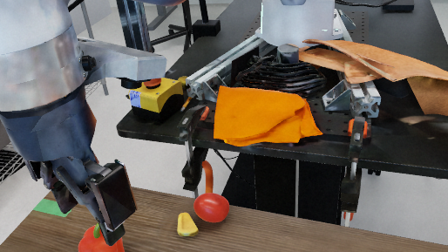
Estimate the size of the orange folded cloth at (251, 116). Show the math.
Actual size ≈ 16.5 cm
Edges: (215, 114), (314, 122)
Size in pixels = √((314 - 215)² + (122 - 114)²) = 99 px
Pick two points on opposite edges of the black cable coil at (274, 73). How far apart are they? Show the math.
Actual size ≈ 15.6 cm
Edges: (244, 69), (326, 81)
Size in pixels = √((326 - 244)² + (81 - 69)²) = 83 px
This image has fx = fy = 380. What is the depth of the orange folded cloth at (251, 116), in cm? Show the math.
Distance = focal length · actual size / size in pixels = 380 · 16.5 / 99 = 63.3 cm
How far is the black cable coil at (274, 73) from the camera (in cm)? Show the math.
Distance = focal length · actual size / size in pixels = 380 · 15.6 / 83 = 71.4 cm
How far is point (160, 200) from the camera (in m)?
0.548
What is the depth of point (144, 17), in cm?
76.5
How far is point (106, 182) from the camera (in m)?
0.319
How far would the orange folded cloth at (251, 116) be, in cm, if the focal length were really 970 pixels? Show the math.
Distance = focal length · actual size / size in pixels = 970 · 16.5 / 99 = 161.7 cm
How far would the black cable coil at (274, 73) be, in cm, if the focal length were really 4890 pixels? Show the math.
Distance = focal length · actual size / size in pixels = 4890 · 15.6 / 83 = 919.1 cm
